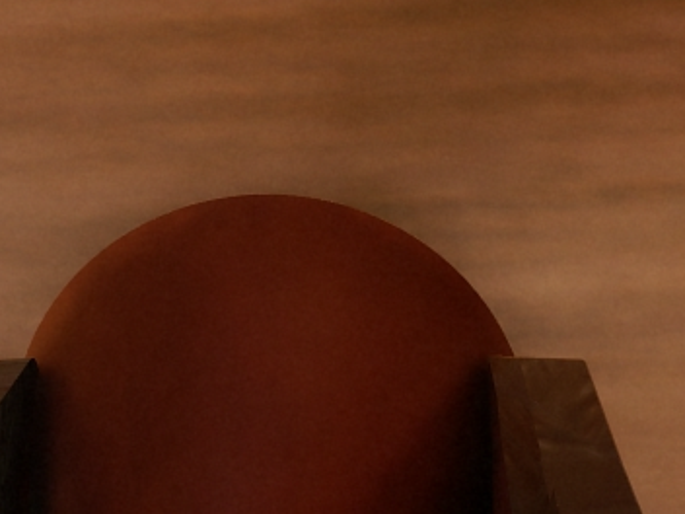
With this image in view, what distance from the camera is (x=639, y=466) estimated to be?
152mm

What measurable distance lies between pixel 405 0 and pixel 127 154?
3.1cm

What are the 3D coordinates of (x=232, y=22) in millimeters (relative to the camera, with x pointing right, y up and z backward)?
(-11, 23, -141)

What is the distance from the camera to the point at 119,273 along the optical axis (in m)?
0.107

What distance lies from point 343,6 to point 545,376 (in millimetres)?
52

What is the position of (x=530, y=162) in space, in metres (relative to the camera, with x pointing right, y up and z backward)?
(0.018, 0.009, -0.144)

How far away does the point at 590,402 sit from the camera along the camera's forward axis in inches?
3.81

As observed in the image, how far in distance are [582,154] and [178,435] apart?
0.066 m

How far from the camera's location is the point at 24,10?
142 millimetres

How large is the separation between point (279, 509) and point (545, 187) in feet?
0.218

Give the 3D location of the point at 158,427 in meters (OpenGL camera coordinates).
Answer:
(-0.011, -0.010, -0.092)

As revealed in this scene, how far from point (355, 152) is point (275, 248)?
41mm

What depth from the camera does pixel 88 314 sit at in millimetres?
106

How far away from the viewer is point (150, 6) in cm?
14.1

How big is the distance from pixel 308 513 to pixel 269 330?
0.60 inches

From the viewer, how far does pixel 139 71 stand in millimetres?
143

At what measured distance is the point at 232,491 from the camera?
0.283ft

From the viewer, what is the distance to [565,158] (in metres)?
0.143
